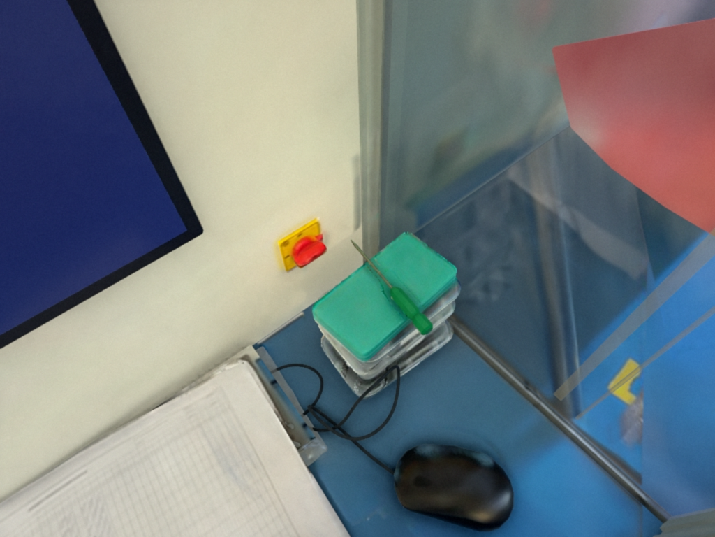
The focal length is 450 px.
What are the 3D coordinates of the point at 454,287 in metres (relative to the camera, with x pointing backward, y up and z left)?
(-0.458, -0.019, -0.098)

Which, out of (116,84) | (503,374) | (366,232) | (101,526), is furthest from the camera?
(366,232)

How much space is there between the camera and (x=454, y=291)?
1.493ft

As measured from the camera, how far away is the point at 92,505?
42.2 centimetres

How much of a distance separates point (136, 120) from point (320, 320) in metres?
0.231

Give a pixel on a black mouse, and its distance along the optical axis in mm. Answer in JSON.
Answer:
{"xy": [451, 496], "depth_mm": 412}

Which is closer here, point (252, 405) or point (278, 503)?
point (278, 503)

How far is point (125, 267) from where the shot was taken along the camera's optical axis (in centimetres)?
32.1

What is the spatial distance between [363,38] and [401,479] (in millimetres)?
390

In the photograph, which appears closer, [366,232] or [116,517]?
[116,517]

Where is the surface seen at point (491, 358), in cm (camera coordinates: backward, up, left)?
(-51.5, -10.2, -15.2)

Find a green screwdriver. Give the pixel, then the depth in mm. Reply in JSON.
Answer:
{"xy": [414, 312], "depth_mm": 407}

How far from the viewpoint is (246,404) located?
475mm

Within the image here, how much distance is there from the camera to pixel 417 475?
0.426 m

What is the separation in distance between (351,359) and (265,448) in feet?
0.400

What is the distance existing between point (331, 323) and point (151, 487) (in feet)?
0.763

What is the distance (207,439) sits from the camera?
0.455 m

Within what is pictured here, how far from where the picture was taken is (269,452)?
44.7cm

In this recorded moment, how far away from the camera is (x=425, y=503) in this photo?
0.415 metres
